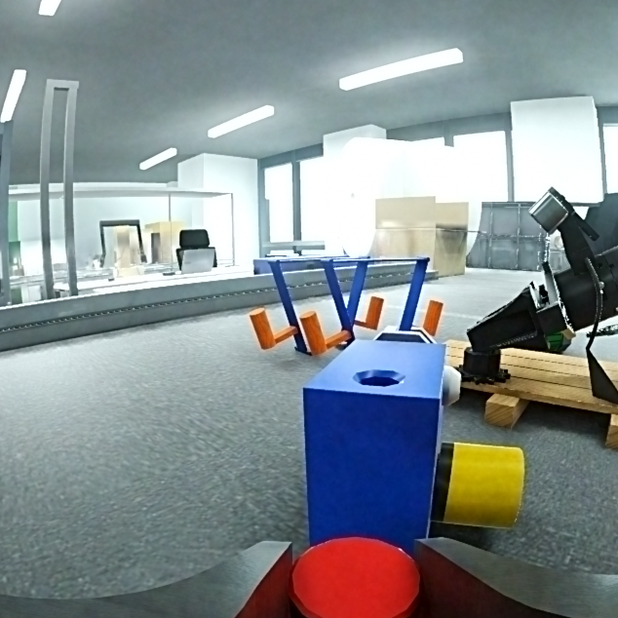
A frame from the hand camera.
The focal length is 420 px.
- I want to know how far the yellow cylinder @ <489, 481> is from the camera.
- Its depth is about 17.0cm.
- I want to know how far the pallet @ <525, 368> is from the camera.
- Its depth is about 39.6cm.
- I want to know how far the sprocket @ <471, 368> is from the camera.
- Its depth is about 37.2cm.
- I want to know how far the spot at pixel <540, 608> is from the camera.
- Its depth is about 2.8cm.
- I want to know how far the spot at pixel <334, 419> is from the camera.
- Its depth is about 16.2cm.
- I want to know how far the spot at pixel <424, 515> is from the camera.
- Its depth is about 15.5cm.
